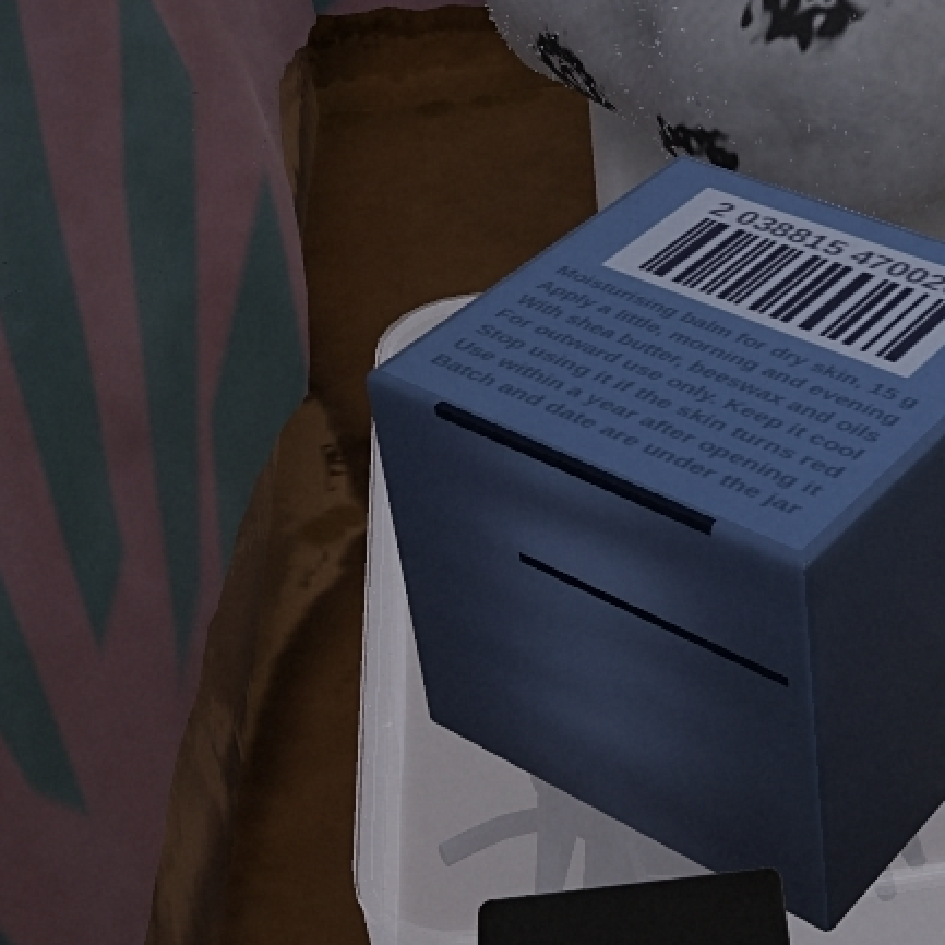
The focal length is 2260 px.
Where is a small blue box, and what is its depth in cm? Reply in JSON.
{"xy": [745, 636], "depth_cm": 14.0}
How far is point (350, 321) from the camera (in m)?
0.252
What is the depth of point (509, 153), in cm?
28.2
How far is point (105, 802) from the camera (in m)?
0.147
